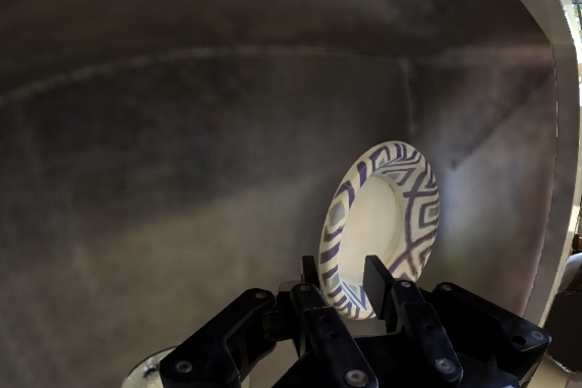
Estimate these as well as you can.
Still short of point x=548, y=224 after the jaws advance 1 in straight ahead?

No.

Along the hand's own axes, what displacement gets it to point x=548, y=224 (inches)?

Move 7.2 in right, 0.9 in up and 0.4 in forward.

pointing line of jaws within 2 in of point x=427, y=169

No.

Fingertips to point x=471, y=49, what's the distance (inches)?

Around 8.2 in to point x=471, y=49.

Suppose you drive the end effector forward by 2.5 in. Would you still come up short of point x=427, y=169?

Yes.

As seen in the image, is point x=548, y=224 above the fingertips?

Yes.

